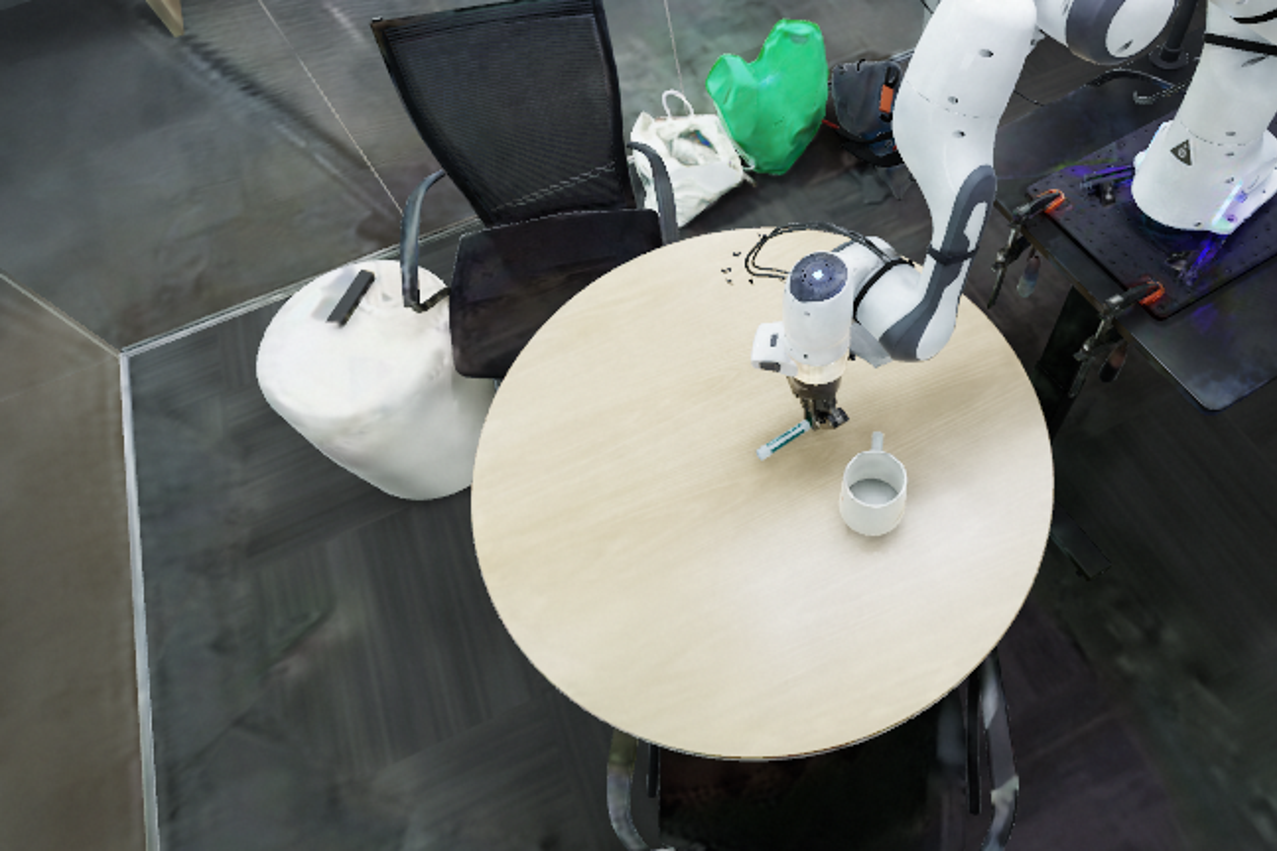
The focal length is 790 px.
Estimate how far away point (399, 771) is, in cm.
176.2
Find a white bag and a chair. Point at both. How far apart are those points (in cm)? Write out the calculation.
White bag: pixel (696, 172), depth ≈ 242.6 cm
Chair: pixel (540, 180), depth ≈ 183.1 cm
Offset across the image ≈ 38.0 cm
Depth offset = 242.6 − 183.1 = 59.5 cm
Distance = √(offset across the image² + depth offset²) = √(38.0² + 59.5²) = 70.6 cm
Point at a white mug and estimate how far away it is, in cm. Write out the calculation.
Location: (875, 475)
Edges: (873, 435), (873, 535)
Apparent span = 535 − 435 = 100 px
Actual span ≈ 14.9 cm
Depth = focal length × actual span ÷ apparent span = 790 × 14.9 ÷ 100 = 117.7 cm
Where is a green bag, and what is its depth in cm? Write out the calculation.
Location: (767, 97)
Edges: (725, 131), (827, 69)
Apparent span = √((827 − 725)² + (131 − 69)²) = 119 px
Actual span ≈ 36.1 cm
Depth = focal length × actual span ÷ apparent span = 790 × 36.1 ÷ 119 = 239.7 cm
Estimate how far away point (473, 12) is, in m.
1.542
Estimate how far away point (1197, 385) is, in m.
1.082
